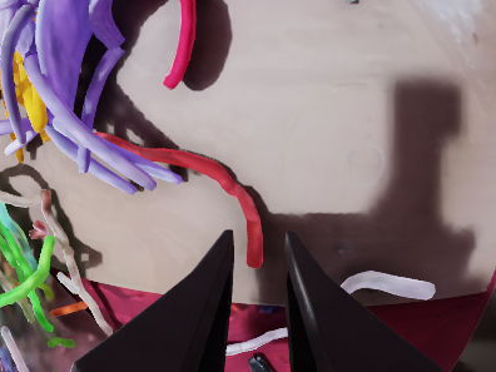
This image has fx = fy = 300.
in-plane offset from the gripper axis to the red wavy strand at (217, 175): left: 17mm / up: 18mm
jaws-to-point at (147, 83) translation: left: 47mm / up: 52mm / forward: 35mm
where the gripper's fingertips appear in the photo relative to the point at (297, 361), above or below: above
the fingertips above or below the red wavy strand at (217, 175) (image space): below
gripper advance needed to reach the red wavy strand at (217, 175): 18mm
